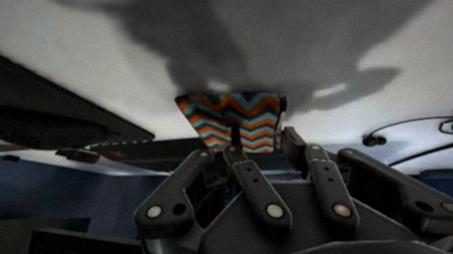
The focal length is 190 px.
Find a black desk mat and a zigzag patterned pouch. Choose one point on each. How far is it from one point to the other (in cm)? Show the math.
Black desk mat: pixel (29, 90), depth ≈ 15.0 cm
Zigzag patterned pouch: pixel (257, 118), depth ≈ 15.0 cm
Difference in the image plane ≈ 17.7 cm
Depth difference = 15.0 − 15.0 = 0.0 cm
Straight-line distance = √(difference in the image plane² + depth difference²) = √(17.7² + 0.0²) = 17.7 cm
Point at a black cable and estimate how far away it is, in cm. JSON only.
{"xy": [420, 154], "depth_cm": 26.1}
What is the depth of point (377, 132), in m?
0.21
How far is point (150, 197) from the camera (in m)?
0.09
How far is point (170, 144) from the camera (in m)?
0.26
